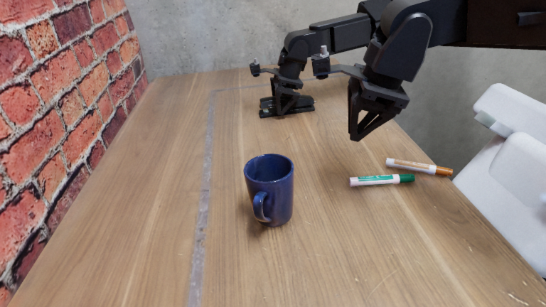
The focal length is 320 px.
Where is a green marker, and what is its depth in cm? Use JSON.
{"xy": [376, 179], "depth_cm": 59.7}
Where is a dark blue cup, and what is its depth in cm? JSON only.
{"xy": [259, 172], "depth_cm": 54.8}
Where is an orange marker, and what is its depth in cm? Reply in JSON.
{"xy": [399, 164], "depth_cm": 63.4}
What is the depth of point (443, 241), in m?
0.48
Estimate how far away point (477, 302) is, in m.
0.40
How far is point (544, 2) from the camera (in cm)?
31.0
